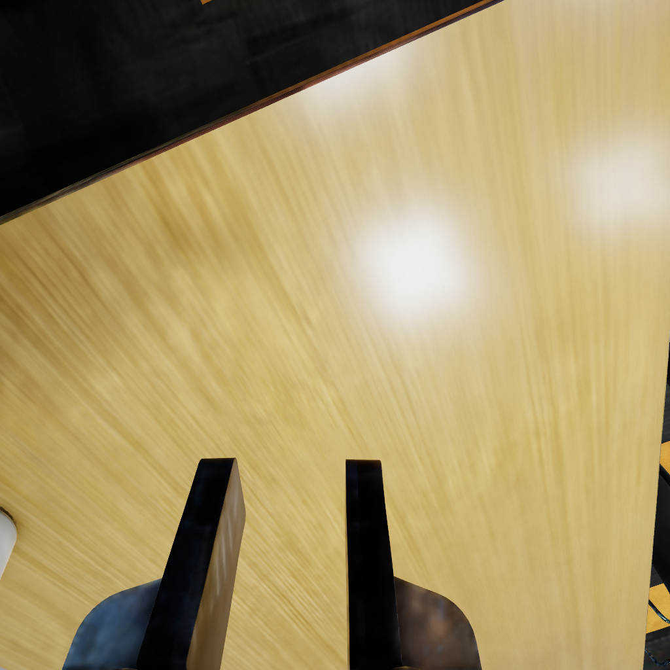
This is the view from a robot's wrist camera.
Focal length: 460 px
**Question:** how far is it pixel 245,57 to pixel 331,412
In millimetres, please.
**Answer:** 824 mm

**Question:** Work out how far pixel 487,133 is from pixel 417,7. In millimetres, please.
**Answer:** 814 mm

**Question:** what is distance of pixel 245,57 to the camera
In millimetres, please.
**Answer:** 899 mm

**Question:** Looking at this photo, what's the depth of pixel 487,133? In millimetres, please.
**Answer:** 273 mm

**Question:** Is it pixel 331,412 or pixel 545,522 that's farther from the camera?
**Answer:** pixel 545,522

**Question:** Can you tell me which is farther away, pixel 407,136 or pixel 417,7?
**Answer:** pixel 417,7

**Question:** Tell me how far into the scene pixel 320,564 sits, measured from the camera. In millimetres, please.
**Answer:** 492 mm

